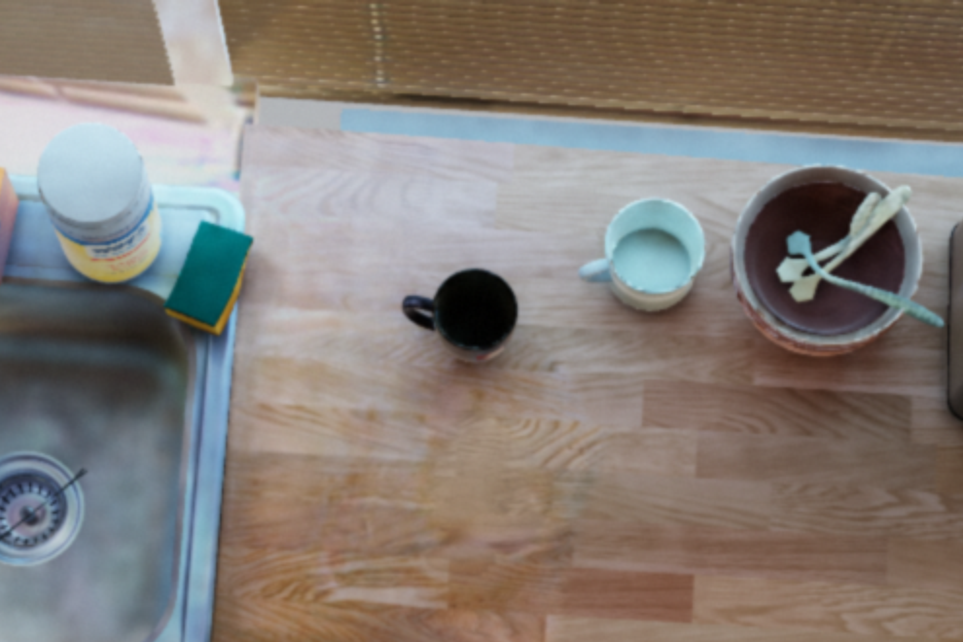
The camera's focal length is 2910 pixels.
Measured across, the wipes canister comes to 0.10 metres.
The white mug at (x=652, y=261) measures 0.10 metres across.
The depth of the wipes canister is 2.79 metres.
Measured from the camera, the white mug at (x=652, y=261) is 3.02 metres away.
